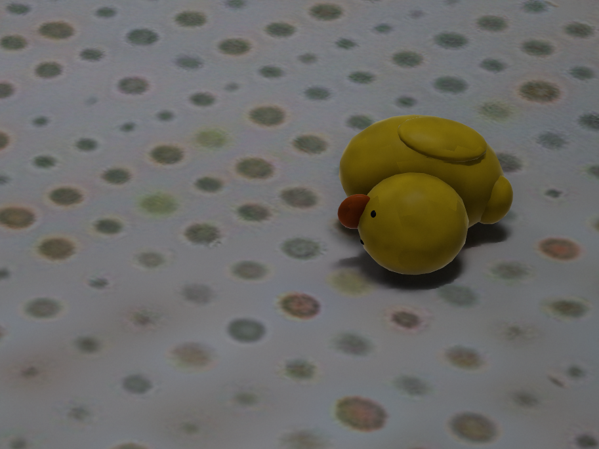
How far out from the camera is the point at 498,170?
559 mm

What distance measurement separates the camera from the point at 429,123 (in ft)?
1.810

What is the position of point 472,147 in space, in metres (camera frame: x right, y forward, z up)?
(0.038, 0.551, 0.017)

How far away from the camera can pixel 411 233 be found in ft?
1.772

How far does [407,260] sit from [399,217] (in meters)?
0.010

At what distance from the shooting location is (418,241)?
541 millimetres

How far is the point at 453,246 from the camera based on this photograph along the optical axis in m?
0.545

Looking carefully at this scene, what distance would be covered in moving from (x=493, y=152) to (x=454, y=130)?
0.013 m

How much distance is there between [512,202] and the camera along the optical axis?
562 mm

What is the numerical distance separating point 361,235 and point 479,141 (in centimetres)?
3.4

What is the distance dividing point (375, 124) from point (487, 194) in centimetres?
2.9

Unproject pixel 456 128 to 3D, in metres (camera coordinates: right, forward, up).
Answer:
(0.035, 0.553, 0.021)

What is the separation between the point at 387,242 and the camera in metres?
0.542

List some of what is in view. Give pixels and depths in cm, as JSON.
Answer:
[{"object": "yellow duck figurine", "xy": [405, 199], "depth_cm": 54.1}]

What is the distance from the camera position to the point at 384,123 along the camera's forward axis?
0.555 metres
